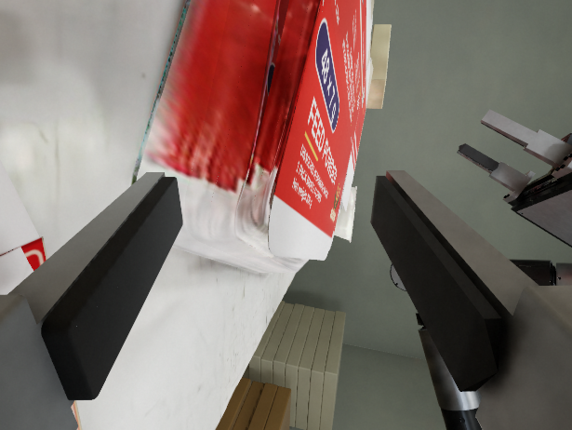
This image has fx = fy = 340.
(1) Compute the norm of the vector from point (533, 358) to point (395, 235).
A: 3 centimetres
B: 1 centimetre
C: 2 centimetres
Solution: A: 3 centimetres
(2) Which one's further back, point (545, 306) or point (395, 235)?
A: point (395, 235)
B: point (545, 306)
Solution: A: point (395, 235)
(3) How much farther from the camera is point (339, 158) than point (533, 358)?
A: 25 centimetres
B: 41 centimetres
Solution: A: 25 centimetres
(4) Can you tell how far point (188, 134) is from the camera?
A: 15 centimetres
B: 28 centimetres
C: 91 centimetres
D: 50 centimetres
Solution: A: 15 centimetres
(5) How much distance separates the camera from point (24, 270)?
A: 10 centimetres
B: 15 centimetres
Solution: A: 10 centimetres
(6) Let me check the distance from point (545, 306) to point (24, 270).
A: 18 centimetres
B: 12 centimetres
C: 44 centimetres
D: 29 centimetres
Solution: B: 12 centimetres
